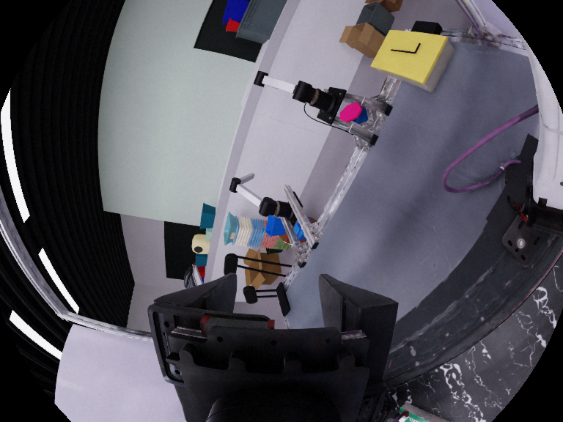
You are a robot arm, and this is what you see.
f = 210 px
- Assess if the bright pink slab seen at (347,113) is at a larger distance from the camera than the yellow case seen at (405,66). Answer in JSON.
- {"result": true}
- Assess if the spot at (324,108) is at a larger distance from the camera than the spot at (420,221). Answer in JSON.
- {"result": true}
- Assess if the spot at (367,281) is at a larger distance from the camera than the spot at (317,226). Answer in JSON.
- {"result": false}
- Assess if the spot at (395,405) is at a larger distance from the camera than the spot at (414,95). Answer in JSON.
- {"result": false}
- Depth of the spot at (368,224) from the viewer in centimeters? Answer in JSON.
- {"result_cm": 50.9}
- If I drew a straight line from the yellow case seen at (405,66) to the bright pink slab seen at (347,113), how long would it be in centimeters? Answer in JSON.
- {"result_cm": 25.6}
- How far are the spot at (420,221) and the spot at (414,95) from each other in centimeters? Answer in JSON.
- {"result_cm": 31.7}
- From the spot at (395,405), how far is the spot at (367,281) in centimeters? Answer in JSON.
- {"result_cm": 32.5}
